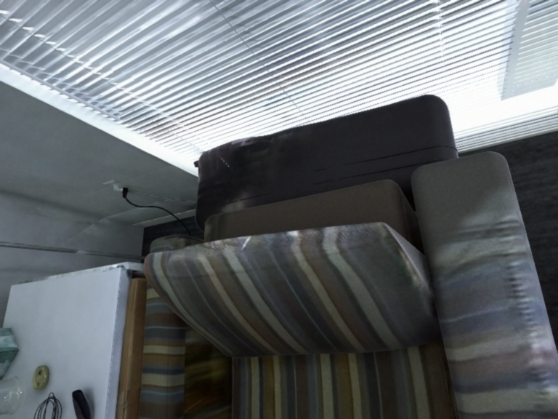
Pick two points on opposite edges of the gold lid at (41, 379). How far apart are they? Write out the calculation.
Real span ≈ 6.4 cm
Edge pixels: (41, 366), (41, 390)
Apparent span = 390 − 366 = 24 px
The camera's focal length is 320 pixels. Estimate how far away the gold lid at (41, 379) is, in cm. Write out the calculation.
Depth = focal length × real span / apparent span = 320 × 6.4 / 24 = 85.3 cm
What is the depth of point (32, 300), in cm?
105.2
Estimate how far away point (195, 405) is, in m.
0.812
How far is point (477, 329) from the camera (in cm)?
50.4
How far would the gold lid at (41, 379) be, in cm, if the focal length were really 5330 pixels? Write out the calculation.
Depth = focal length × real span / apparent span = 5330 × 6.4 / 24 = 1421.3 cm
